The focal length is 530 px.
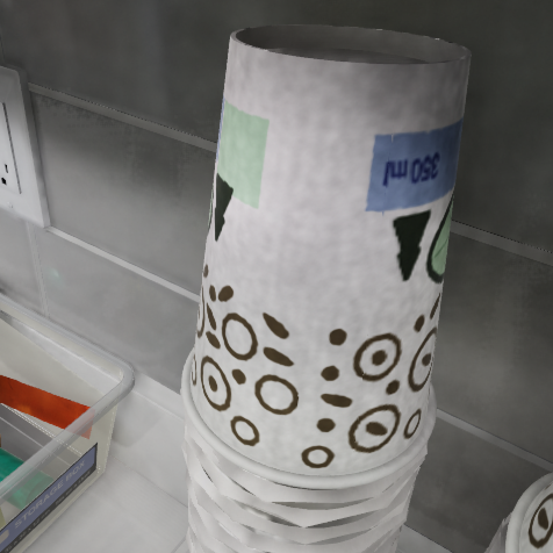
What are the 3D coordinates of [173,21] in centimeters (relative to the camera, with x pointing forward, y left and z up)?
(25.3, 5.0, 12.4)

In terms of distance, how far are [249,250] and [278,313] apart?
0.057 feet

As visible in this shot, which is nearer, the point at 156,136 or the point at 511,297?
the point at 511,297

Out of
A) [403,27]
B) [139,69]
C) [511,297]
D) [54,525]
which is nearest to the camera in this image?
[403,27]

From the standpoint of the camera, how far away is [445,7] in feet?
0.625

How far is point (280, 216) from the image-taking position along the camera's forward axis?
0.122m

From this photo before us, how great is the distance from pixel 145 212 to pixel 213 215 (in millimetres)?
194

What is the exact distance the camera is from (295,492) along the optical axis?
157 mm

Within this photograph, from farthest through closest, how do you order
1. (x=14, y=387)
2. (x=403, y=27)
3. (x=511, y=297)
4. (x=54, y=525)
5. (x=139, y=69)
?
(x=14, y=387), (x=54, y=525), (x=139, y=69), (x=511, y=297), (x=403, y=27)

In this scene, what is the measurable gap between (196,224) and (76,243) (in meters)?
0.123

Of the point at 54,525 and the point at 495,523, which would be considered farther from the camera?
the point at 54,525

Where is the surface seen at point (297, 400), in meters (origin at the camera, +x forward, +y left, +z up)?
(0.142, -0.006, -0.033)

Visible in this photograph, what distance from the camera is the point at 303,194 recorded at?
0.387 feet

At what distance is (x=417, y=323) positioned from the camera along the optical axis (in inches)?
5.56

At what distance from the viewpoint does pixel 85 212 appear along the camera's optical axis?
358 mm

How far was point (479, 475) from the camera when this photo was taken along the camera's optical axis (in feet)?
0.927

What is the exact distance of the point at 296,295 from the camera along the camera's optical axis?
12.9cm

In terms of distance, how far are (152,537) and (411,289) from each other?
1.216 feet

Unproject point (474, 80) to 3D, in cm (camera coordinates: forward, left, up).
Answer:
(19.7, -7.4, 7.4)

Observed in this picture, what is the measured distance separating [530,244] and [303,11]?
134mm

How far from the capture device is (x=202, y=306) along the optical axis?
15.9 cm

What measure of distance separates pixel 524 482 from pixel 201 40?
271 millimetres

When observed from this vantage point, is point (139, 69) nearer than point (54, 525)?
Yes
